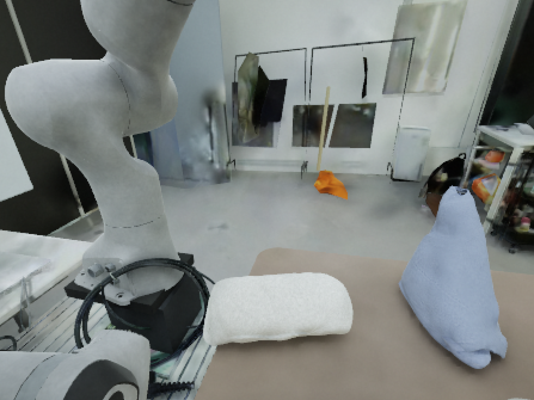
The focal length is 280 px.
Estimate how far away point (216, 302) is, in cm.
41.7
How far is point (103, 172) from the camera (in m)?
0.428
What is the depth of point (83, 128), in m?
0.374
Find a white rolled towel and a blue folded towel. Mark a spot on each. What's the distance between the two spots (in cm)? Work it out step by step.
White rolled towel: pixel (240, 322), depth ≈ 40.7 cm
Blue folded towel: pixel (440, 285), depth ≈ 43.1 cm
Difference across the image ≈ 30.6 cm
Depth difference = 43.1 - 40.7 = 2.4 cm
Total distance = √(difference across the image² + depth difference²) = √(30.6² + 2.4²) = 30.7 cm
